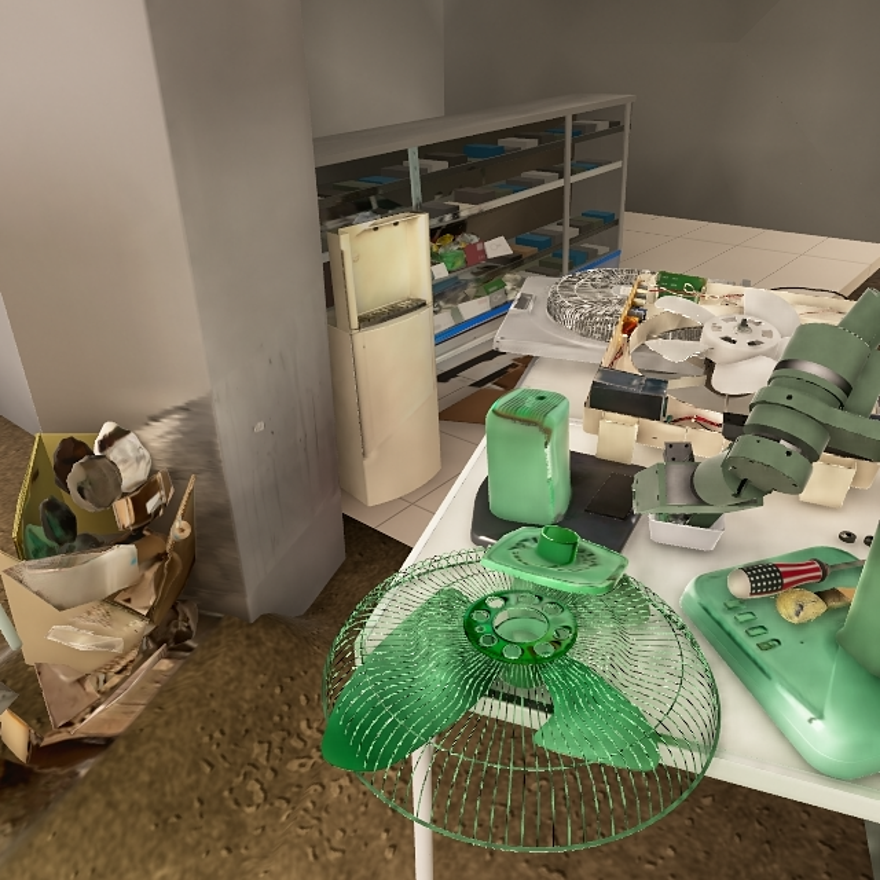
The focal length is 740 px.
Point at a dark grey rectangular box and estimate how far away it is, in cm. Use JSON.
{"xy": [637, 388], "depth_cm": 100.9}
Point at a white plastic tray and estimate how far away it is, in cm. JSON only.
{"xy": [693, 534], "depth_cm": 86.6}
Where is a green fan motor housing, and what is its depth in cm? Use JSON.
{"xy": [534, 414], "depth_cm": 87.3}
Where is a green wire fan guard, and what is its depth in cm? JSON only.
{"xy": [513, 598], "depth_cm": 71.2}
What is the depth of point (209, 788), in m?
1.32
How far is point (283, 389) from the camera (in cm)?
156.8
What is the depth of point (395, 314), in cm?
198.4
